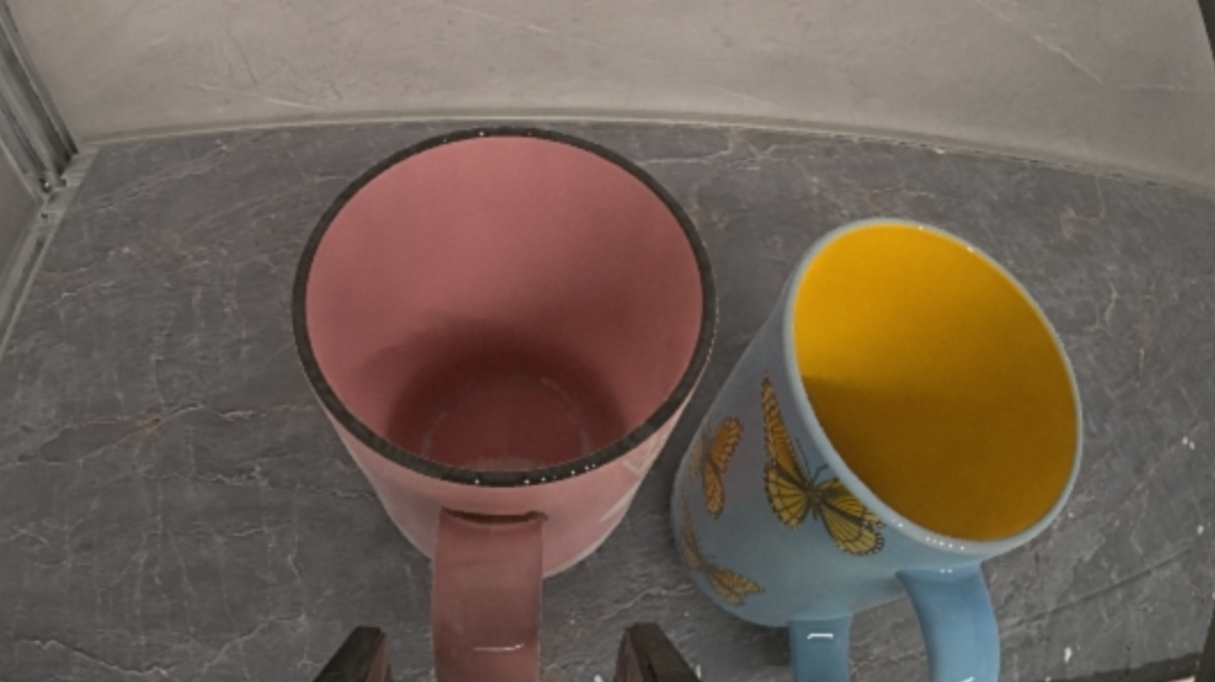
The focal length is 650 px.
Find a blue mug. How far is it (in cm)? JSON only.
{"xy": [916, 346], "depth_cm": 17.5}
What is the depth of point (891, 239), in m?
0.15
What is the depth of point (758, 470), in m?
0.14
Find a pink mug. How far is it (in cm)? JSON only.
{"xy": [445, 371], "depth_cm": 22.7}
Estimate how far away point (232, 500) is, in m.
0.22
